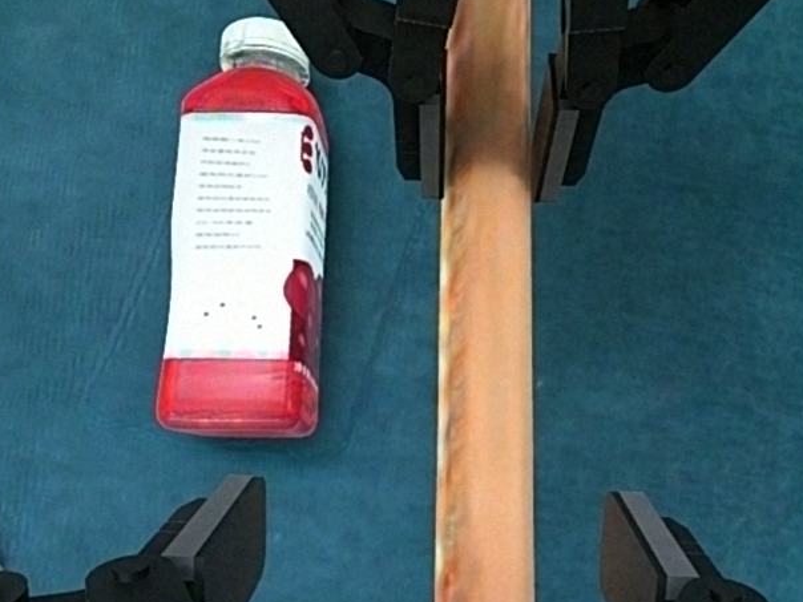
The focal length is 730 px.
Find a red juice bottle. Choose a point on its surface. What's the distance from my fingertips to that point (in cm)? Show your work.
Where the fingertips would meet: pixel (434, 526), depth ~ 15.2 cm
Red juice bottle: pixel (243, 301), depth ~ 29.8 cm
Ahead = object depth - fingertip depth = 29.8 - 15.2 = 14.6 cm
Right of the fingertips ~ -8.2 cm
Down from the fingertips ~ -5.3 cm
Straight-line distance = sqrt(ahead**2 + right**2 + down**2) = sqrt(14.6**2 + (-8.2)**2 + (-5.3)**2) = 17.6 cm
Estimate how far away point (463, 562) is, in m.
0.182
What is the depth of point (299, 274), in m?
0.304
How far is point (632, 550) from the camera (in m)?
0.129
